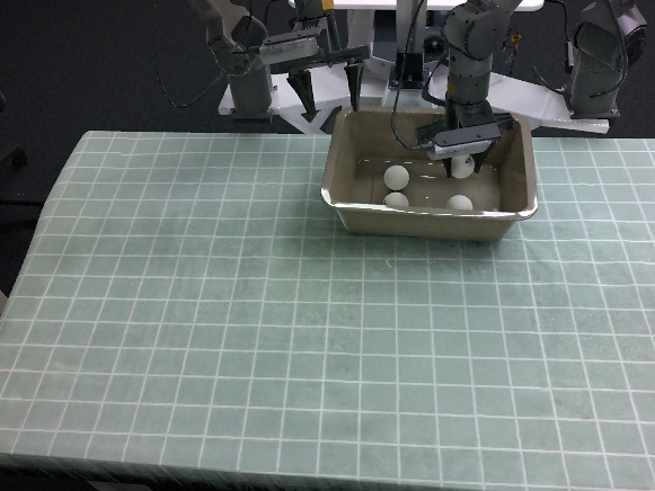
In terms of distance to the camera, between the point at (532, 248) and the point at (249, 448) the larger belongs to the point at (532, 248).
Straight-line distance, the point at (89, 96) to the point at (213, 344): 195.5 centimetres.
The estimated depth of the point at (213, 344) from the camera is 78.9 centimetres.
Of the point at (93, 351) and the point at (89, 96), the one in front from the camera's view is the point at (93, 351).
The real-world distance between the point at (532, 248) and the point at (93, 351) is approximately 65.2 centimetres.
